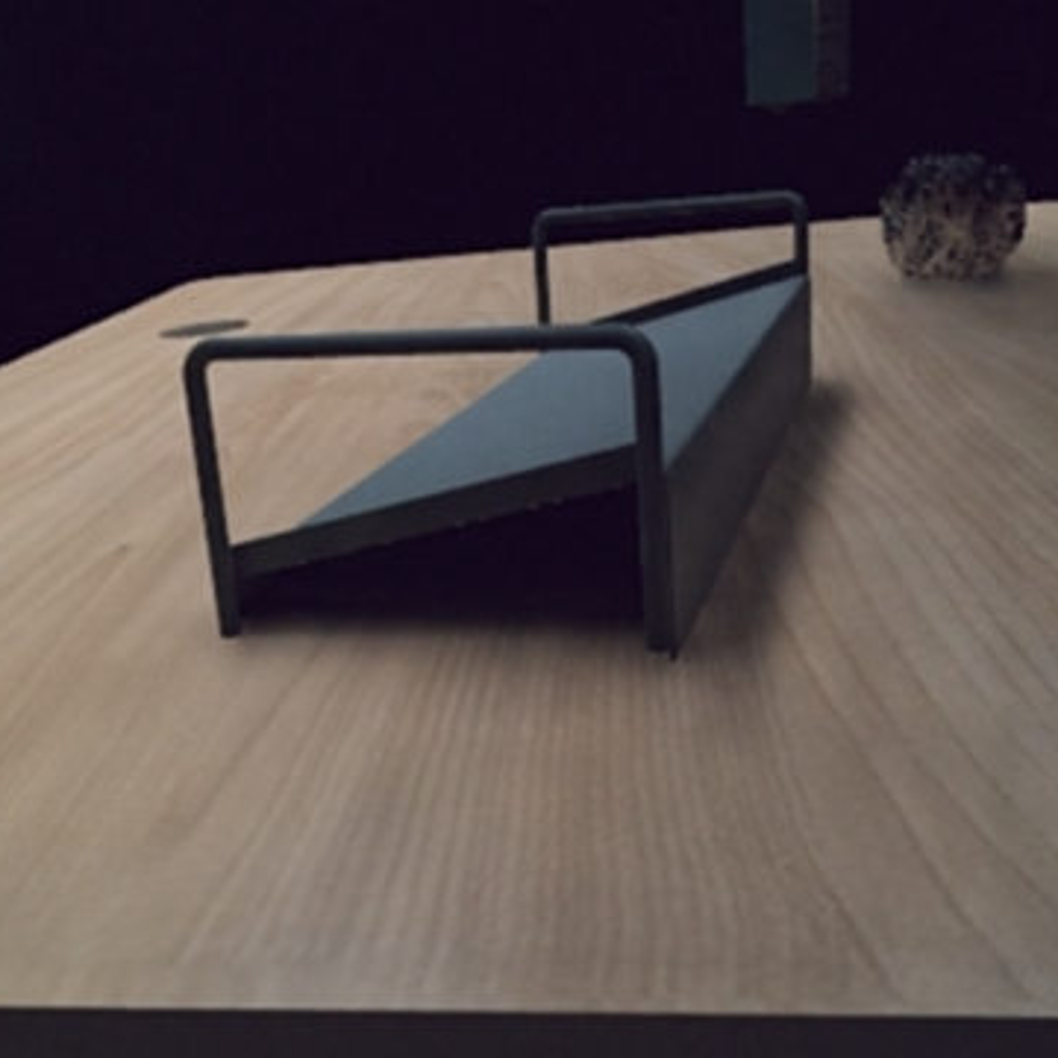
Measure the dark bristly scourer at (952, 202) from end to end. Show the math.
Real size: about 5.7 cm
Endpoints: (948, 153), (959, 278)
Size in pixels = sqrt((959 - 948)^2 + (278 - 153)^2) = 125 px
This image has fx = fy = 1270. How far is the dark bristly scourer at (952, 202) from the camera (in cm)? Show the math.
Depth = focal length * real size / size in pixels = 1270 * 5.7 / 125 = 57.9 cm
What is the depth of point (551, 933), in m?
0.157
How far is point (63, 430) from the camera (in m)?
0.475
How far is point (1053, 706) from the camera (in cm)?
19.8
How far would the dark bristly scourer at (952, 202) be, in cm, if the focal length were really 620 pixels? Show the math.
Depth = focal length * real size / size in pixels = 620 * 5.7 / 125 = 28.3 cm
